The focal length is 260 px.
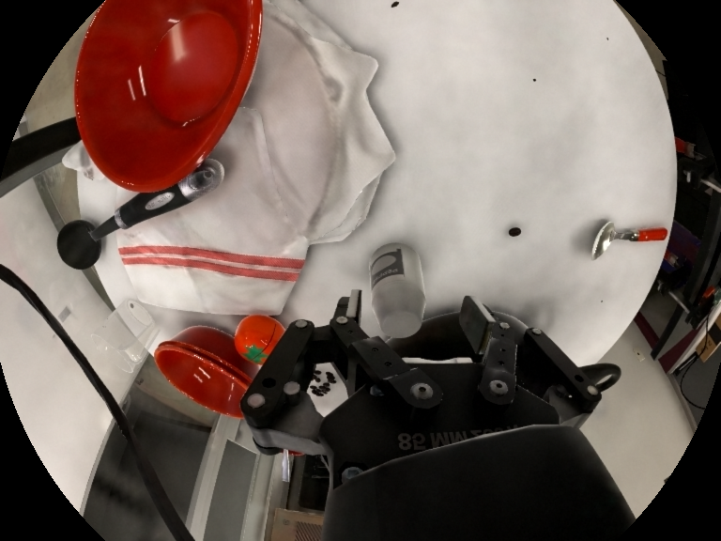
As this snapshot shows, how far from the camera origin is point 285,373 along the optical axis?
8.2 centimetres

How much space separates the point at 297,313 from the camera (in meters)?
0.262

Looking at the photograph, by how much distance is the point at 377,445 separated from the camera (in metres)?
0.058

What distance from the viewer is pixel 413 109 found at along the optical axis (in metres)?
0.146

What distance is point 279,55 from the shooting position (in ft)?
0.383

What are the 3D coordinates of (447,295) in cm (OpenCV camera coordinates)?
(8.4, 2.4, 23.8)

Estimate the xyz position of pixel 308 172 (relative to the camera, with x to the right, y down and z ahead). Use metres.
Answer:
(-0.036, -0.068, 0.166)

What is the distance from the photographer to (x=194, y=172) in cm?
14.6

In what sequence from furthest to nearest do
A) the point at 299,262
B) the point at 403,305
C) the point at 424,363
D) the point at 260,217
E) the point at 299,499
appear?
1. the point at 299,499
2. the point at 299,262
3. the point at 260,217
4. the point at 403,305
5. the point at 424,363

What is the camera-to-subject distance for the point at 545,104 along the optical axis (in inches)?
5.03

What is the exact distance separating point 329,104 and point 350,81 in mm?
20

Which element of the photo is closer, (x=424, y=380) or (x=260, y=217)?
(x=424, y=380)

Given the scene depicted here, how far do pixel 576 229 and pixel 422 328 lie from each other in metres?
0.187

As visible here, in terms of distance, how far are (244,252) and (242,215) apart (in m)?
0.035

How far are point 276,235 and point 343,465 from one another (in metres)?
0.177

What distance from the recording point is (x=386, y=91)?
0.458 ft

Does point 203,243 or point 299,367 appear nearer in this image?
point 299,367
